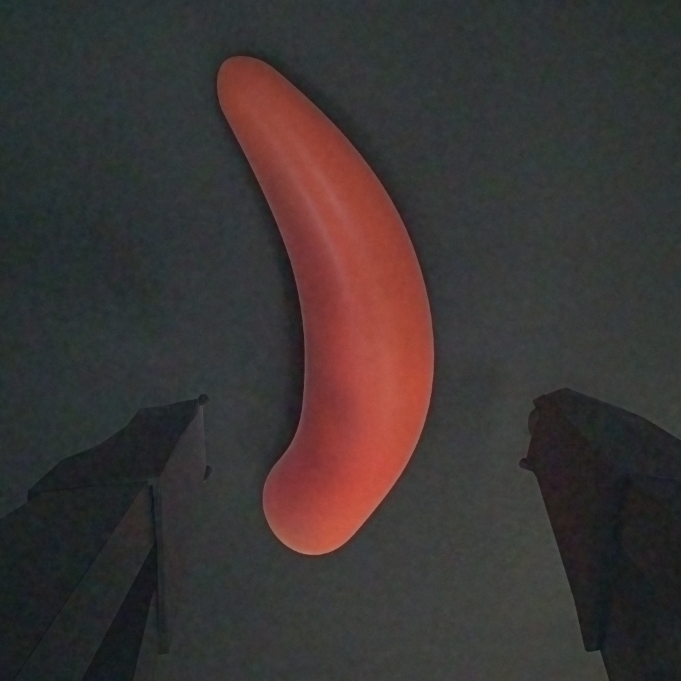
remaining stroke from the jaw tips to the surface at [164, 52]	0.6 inches
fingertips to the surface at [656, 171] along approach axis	0.7 inches
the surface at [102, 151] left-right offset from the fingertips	left by 1.5 inches
